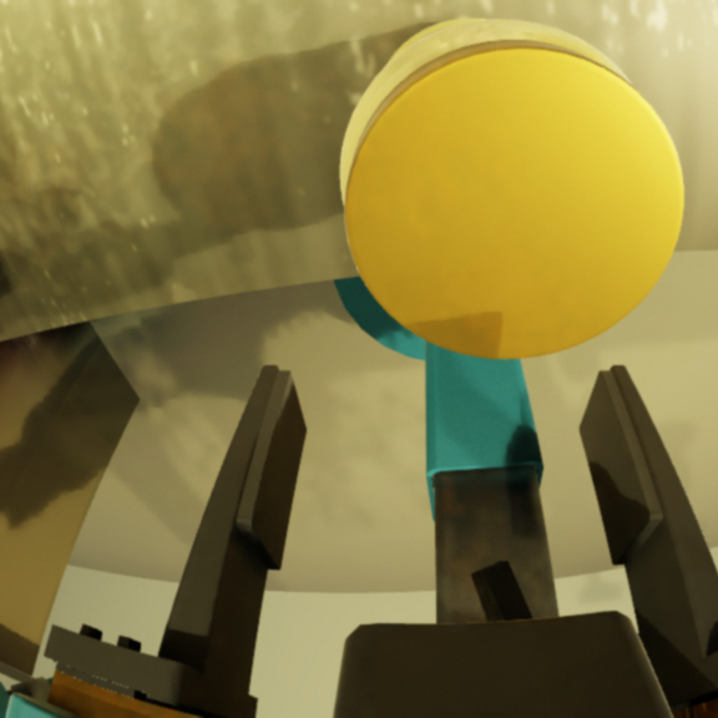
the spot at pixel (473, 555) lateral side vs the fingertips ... right
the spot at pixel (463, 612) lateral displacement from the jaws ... right by 3.4 cm
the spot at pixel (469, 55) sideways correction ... right by 0.4 cm
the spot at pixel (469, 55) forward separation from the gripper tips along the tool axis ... 3.0 cm
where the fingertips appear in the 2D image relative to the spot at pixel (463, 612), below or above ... above
